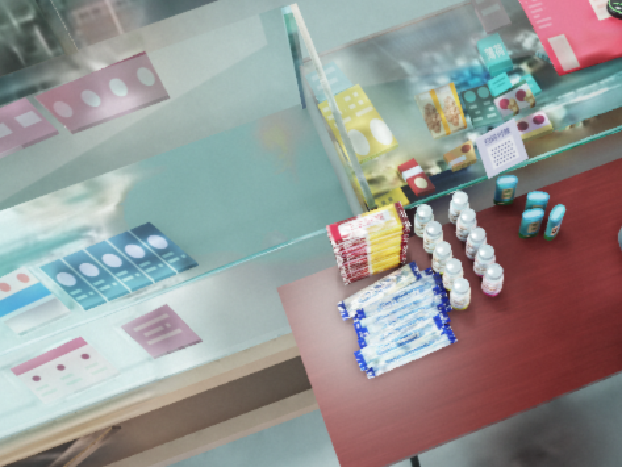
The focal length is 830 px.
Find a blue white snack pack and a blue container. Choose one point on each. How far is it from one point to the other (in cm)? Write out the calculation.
Blue white snack pack: at (392, 362), depth ≈ 153.7 cm
Blue container: at (530, 215), depth ≈ 155.4 cm
Difference across the image ≈ 37.7 cm
Depth difference = 155.4 - 153.7 = 1.7 cm
Distance = √(difference across the image² + depth difference²) = √(37.7² + 1.7²) = 37.7 cm
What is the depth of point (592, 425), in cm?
218.8
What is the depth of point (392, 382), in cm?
152.8
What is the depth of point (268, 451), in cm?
225.8
